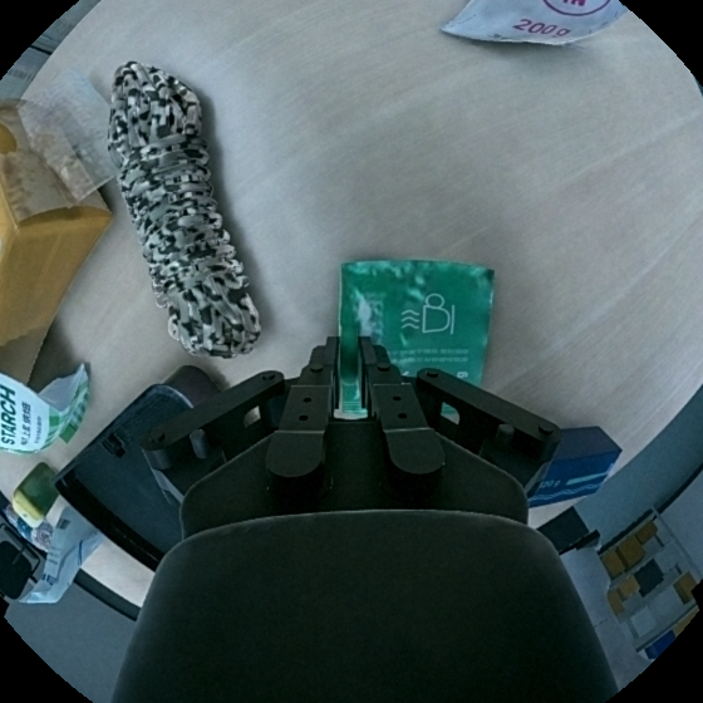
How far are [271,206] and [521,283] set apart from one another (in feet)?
0.499

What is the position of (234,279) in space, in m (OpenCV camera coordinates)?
(-0.056, -0.035, 0.135)

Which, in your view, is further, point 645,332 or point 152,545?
point 152,545

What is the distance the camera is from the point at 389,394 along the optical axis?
0.292 feet

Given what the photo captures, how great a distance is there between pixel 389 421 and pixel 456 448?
2.0 centimetres

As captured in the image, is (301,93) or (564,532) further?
(564,532)

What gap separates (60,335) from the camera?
0.166 m

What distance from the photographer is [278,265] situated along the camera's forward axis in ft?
0.513

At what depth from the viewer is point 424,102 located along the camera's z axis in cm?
12.1

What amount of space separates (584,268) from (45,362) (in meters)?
0.443

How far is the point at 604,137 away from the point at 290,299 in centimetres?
24.7

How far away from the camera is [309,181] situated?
5.48 inches

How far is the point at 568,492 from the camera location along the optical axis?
0.188 metres

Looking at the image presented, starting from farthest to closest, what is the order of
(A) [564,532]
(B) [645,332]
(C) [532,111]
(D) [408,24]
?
(A) [564,532], (B) [645,332], (C) [532,111], (D) [408,24]

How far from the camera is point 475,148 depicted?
0.132 meters

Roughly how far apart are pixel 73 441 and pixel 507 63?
1.578ft

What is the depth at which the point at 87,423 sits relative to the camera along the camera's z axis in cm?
19.9

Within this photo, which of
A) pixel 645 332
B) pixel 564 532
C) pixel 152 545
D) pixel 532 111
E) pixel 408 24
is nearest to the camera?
pixel 408 24

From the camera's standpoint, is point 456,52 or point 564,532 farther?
point 564,532

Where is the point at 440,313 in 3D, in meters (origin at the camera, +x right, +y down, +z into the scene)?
(0.049, -0.021, 0.163)

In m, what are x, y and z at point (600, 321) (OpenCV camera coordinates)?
(0.188, -0.021, 0.173)

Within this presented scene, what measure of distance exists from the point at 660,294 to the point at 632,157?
0.122 meters

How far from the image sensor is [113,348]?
0.172 metres
